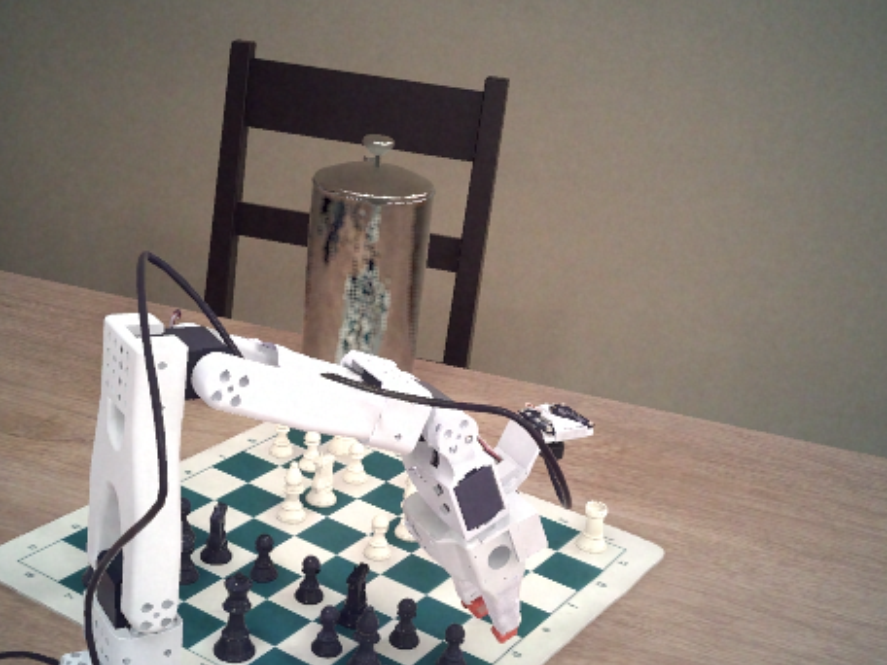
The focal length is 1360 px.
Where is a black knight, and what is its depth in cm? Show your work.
Pixel: (212, 553)
Endpoints: (216, 504), (216, 565)
Size in pixels = 565 - 504 = 61 px
True size ≈ 4.3 cm
Depth = focal length * true size / size in pixels = 1360 * 4.3 / 61 = 95.9 cm
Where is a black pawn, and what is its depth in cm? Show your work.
Pixel: (329, 613)
Endpoints: (326, 606), (326, 659)
Size in pixels = 659 - 606 = 53 px
True size ≈ 3.4 cm
Depth = focal length * true size / size in pixels = 1360 * 3.4 / 53 = 87.2 cm
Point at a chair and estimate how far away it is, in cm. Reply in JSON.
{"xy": [471, 121], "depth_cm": 193.9}
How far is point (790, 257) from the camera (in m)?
2.583
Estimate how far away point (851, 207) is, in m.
2.515
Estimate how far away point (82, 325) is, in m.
1.312
